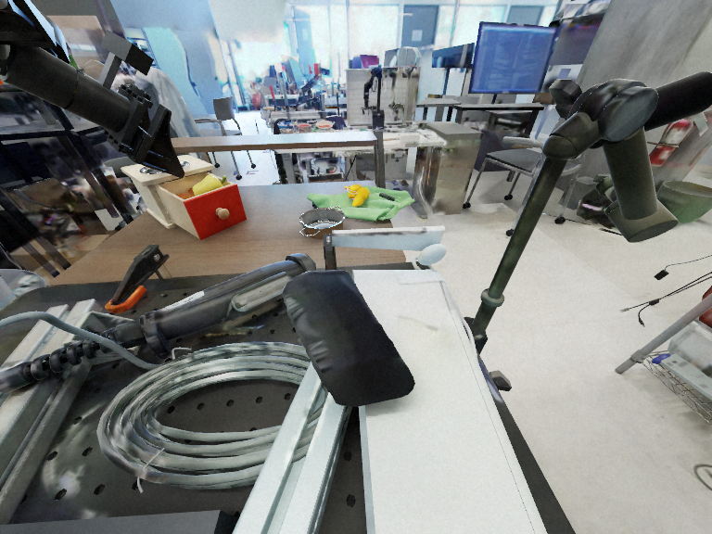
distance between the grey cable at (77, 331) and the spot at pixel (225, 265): 11 inches.
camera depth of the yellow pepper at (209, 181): 20 inches.
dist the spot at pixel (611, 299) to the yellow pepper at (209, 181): 76 inches.
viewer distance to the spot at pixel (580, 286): 56 inches.
